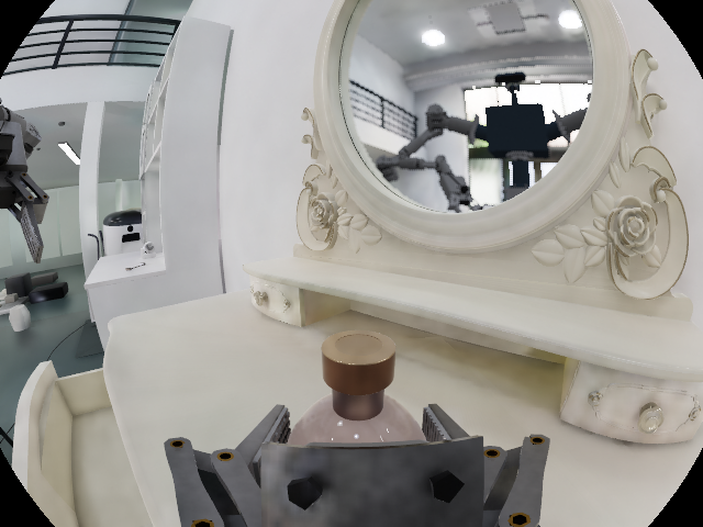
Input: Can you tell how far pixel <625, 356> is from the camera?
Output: In this image, the depth of pixel <625, 356> is roughly 12.8 cm.
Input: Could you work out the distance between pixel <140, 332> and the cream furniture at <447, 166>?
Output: As the crow flies, pixel <140, 332> to the cream furniture at <447, 166> is 57.6 cm.
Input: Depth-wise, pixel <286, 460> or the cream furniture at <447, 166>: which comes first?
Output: Measured from the camera, the closer of pixel <286, 460> and the cream furniture at <447, 166> is pixel <286, 460>.
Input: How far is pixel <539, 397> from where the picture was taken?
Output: The camera is separated from pixel <539, 397> by 22.1 cm.
